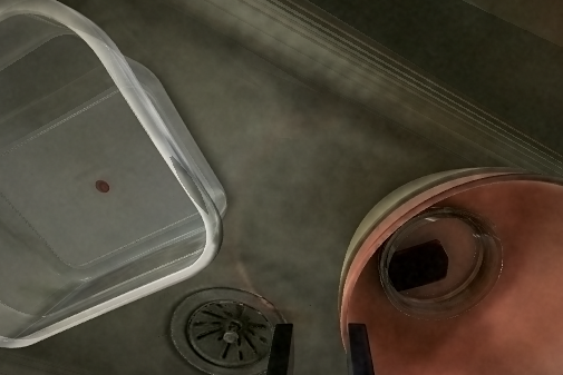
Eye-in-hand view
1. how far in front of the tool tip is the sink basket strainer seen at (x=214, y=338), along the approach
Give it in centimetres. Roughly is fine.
12cm
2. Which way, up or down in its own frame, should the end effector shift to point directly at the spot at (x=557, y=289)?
down
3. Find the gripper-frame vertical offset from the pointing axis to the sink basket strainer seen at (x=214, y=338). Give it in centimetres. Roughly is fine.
down by 14cm
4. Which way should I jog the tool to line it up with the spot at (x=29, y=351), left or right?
left
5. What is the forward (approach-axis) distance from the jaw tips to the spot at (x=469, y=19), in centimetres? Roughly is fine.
3cm
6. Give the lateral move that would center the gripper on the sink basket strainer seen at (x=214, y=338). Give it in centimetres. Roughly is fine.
left by 11cm
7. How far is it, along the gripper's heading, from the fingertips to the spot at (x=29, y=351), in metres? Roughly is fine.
0.09m
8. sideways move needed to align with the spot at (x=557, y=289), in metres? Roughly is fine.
right by 0.15m
